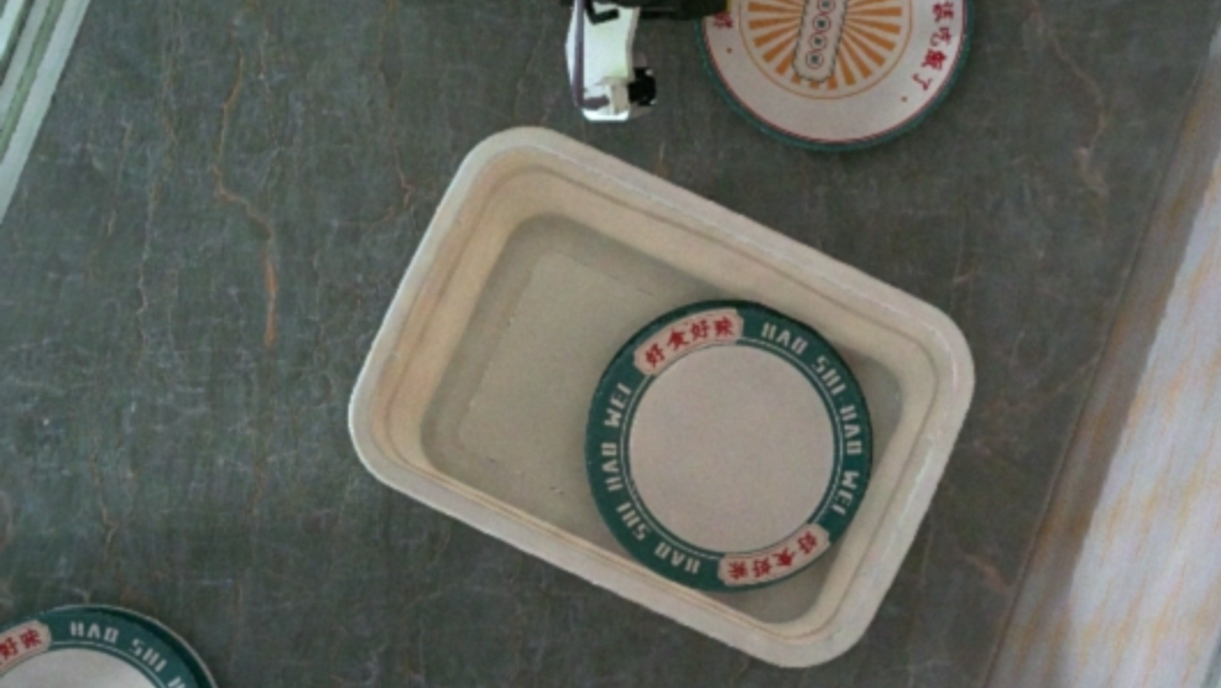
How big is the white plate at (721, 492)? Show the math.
Actual size ≈ 18.0 cm
Edge pixels: (600, 513), (853, 386)
Size in the image = √((853 − 600)² + (513 − 386)²) = 283 px
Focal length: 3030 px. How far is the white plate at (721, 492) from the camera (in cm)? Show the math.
Distance = focal length × actual size ÷ size in the image = 3030 × 18.0 ÷ 283 = 192.7 cm
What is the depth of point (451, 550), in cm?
195.5
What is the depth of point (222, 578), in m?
1.950
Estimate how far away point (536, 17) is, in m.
1.987
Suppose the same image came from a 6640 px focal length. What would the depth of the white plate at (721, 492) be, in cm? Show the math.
Distance = focal length × actual size ÷ size in the image = 6640 × 18.0 ÷ 283 = 422.3 cm
